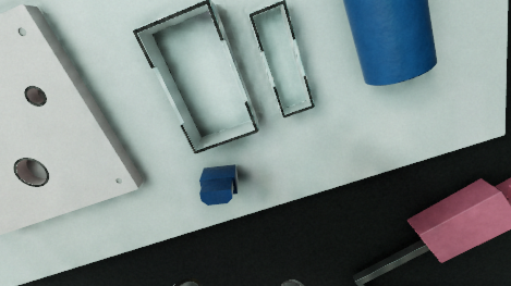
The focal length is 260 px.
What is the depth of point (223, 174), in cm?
15.4
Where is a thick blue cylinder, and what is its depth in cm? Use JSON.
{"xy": [369, 0], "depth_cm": 10.6}
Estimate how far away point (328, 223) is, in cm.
19.3
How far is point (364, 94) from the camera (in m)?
0.150
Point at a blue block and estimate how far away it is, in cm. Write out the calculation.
Location: (213, 188)
Edge pixels: (200, 187), (237, 183)
Size in pixels = √((237 − 200)² + (187 − 183)²) = 37 px
Real size ≈ 2.1 cm
Distance from the camera = focal length × real size / size in pixels = 260 × 2.1 / 37 = 14.8 cm
